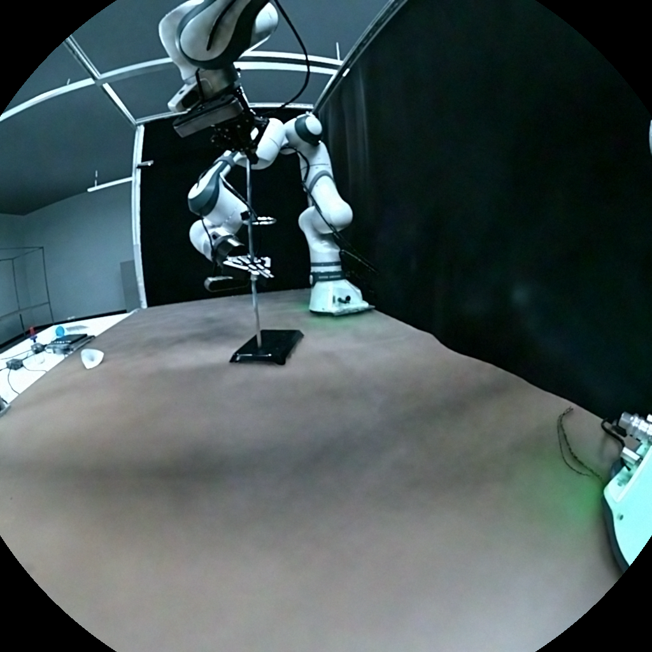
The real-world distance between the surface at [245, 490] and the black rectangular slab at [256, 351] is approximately 382 mm.
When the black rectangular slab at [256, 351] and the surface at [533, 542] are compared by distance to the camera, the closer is the surface at [533, 542].
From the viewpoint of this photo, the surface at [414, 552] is 165 mm away.
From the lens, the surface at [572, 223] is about 285 mm away.
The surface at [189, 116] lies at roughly 287 mm from the camera.
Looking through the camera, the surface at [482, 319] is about 517 mm away.
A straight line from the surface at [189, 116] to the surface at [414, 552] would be 613 mm long.
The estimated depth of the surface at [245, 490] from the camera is 247 mm.
